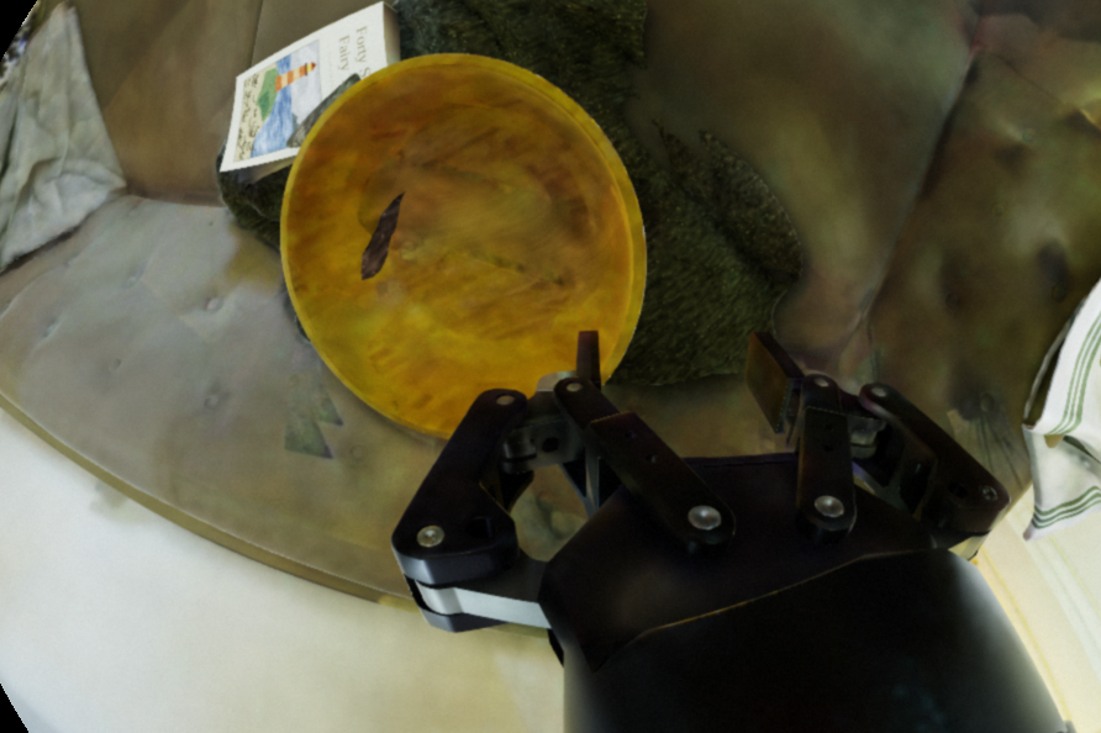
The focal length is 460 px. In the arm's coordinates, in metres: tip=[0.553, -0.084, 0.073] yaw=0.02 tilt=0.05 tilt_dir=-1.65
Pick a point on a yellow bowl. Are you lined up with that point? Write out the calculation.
Yellow bowl: pixel (431, 325)
Going straight down, the gripper lands at: (641, 261)
Error right in the picture ≈ -0.178 m
Error up in the picture ≈ -0.095 m
Picture right, in the arm's axes = (cos(yaw), sin(yaw)) = (cos(0.02), sin(0.02)) = (1.000, 0.020)
Picture up, in the arm's axes = (-sin(yaw), cos(yaw)) = (-0.020, 1.000)
Move = error right × picture right + error up × picture up = -0.178 × (1.000, 0.020) + (-0.095) × (-0.020, 1.000) = (-0.176, -0.099) m
Goal = tip + move = (0.553, -0.084) + (-0.176, -0.099) = (0.377, -0.183) m
Length of the move = √((-0.176)² + (-0.099)²) = 0.202 m
Lined up (within 0.02 m)? 0.202 ≥ 0.02, so no
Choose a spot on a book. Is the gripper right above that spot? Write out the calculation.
Book: pixel (307, 75)
Going straight down, the gripper lands at: (641, 261)
Error right in the picture ≈ -0.285 m
Error up in the picture ≈ 0.155 m
Picture right, in the arm's axes = (cos(yaw), sin(yaw)) = (cos(0.02), sin(0.02)) = (1.000, 0.020)
Picture up, in the arm's axes = (-sin(yaw), cos(yaw)) = (-0.020, 1.000)
Move = error right × picture right + error up × picture up = -0.285 × (1.000, 0.020) + 0.155 × (-0.020, 1.000) = (-0.288, 0.149) m
Goal = tip + move = (0.553, -0.084) + (-0.288, 0.149) = (0.265, 0.065) m
Length of the move = √((-0.288)² + 0.149²) = 0.324 m
Lined up (within 0.02 m)? 0.324 ≥ 0.02, so no
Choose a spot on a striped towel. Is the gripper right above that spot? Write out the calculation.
Striped towel: pixel (1094, 421)
Going straight down, the gripper lands at: (641, 261)
Error right in the picture ≈ 0.394 m
Error up in the picture ≈ -0.066 m
Picture right, in the arm's axes = (cos(yaw), sin(yaw)) = (cos(0.02), sin(0.02)) = (1.000, 0.020)
Picture up, in the arm's axes = (-sin(yaw), cos(yaw)) = (-0.020, 1.000)
Move = error right × picture right + error up × picture up = 0.394 × (1.000, 0.020) + (-0.066) × (-0.020, 1.000) = (0.395, -0.058) m
Goal = tip + move = (0.553, -0.084) + (0.395, -0.058) = (0.948, -0.142) m
Length of the move = √(0.395² + (-0.058)²) = 0.399 m
Lined up (within 0.02 m)? 0.399 ≥ 0.02, so no
